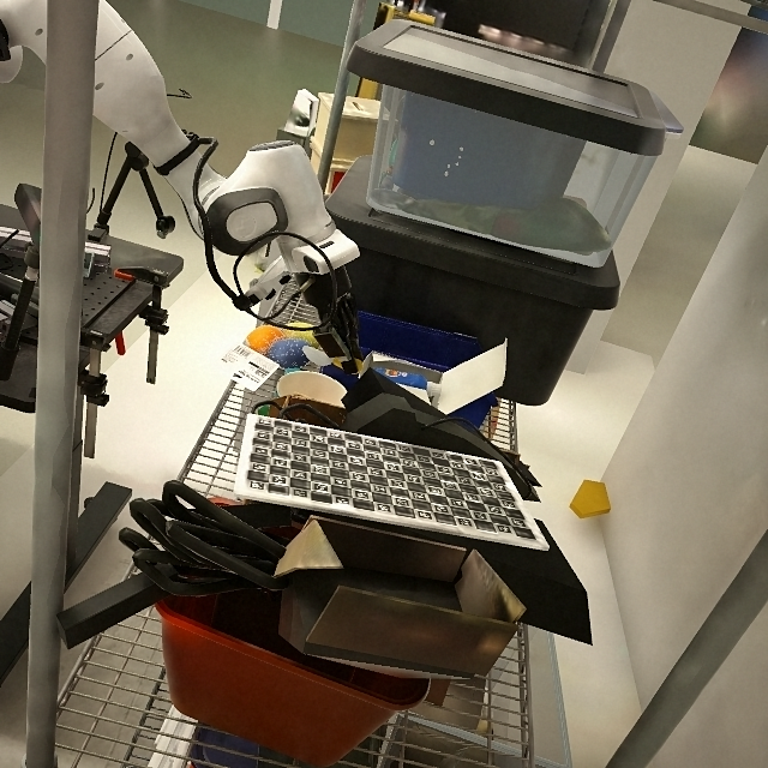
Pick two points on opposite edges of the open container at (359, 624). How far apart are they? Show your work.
True size ~ 32.0 cm
Opposite edges: (105, 590), (473, 676)
Size in the image = sqrt((473 - 105)**2 + (676 - 590)**2) = 378 px
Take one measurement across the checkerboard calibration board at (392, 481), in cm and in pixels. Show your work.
True size ~ 29.5 cm
Opposite edges: (240, 454), (526, 506)
Size in the image = sqrt((526 - 240)**2 + (506 - 454)**2) = 291 px
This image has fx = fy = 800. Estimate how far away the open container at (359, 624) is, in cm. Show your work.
Depth = focal length * true size / size in the image = 800 * 32.0 / 378 = 67.7 cm
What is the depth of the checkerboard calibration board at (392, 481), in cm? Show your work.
Depth = focal length * true size / size in the image = 800 * 29.5 / 291 = 81.1 cm
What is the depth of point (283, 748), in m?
0.843
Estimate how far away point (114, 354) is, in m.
2.695
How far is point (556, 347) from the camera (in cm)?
150.4
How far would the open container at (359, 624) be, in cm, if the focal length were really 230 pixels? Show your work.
Depth = focal length * true size / size in the image = 230 * 32.0 / 378 = 19.5 cm
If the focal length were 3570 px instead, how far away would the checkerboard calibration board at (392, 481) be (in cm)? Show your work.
Depth = focal length * true size / size in the image = 3570 * 29.5 / 291 = 361.9 cm
